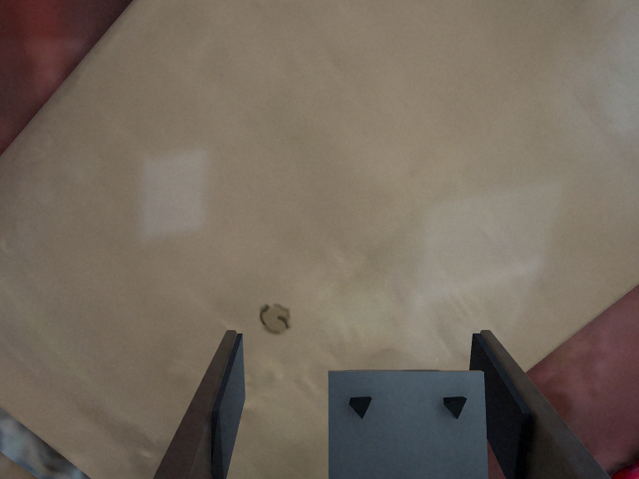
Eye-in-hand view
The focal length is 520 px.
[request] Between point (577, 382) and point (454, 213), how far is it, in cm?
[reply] 15.1
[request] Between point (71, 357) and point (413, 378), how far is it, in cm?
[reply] 27.5
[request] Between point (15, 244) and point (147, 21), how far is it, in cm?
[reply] 14.3
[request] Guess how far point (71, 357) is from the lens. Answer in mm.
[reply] 308
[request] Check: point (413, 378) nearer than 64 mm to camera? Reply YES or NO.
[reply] NO.
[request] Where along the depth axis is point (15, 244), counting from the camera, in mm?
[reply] 293
